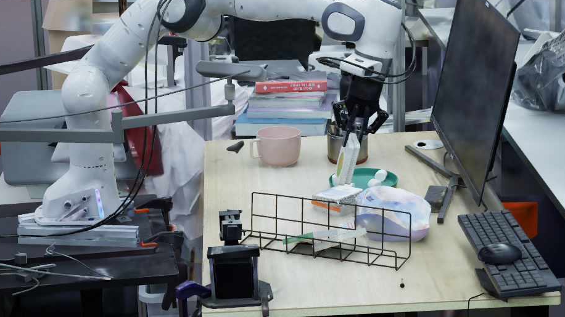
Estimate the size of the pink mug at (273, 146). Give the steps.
True span ≈ 14.6 cm
Edges: (249, 146), (300, 146)
Span in pixels = 300 - 249 = 51 px
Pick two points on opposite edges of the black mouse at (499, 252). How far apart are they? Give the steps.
True span ≈ 9.1 cm
Edges: (478, 252), (521, 252)
Span in pixels = 521 - 478 = 43 px
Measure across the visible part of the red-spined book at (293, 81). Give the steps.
True span ≈ 22.6 cm
Edges: (255, 83), (326, 81)
Span in pixels = sqrt((326 - 255)^2 + (83 - 81)^2) = 71 px
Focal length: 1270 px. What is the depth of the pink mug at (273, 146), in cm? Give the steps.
Distance = focal length * true span / span in pixels = 1270 * 14.6 / 51 = 363.6 cm
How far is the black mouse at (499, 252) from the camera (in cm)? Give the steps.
Distance = focal length * true span / span in pixels = 1270 * 9.1 / 43 = 268.8 cm
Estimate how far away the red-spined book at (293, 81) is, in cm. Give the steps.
Distance = focal length * true span / span in pixels = 1270 * 22.6 / 71 = 404.3 cm
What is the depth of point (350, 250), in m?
2.954
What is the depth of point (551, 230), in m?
4.314
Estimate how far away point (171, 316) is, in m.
4.078
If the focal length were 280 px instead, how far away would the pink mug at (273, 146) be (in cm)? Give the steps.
Distance = focal length * true span / span in pixels = 280 * 14.6 / 51 = 80.2 cm
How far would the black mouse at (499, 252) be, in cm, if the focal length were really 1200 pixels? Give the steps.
Distance = focal length * true span / span in pixels = 1200 * 9.1 / 43 = 254.0 cm
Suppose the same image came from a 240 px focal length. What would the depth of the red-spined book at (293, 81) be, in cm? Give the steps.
Distance = focal length * true span / span in pixels = 240 * 22.6 / 71 = 76.4 cm
